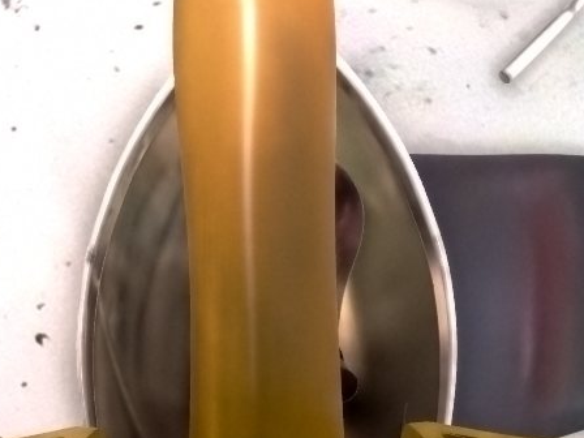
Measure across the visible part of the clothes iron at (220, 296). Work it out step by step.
True span ≈ 13.3 cm
Endpoints: (79, 296), (453, 296)
Apparent span = 453 - 79 = 374 px
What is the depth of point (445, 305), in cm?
16.1
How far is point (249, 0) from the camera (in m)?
0.07
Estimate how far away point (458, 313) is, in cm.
19.0
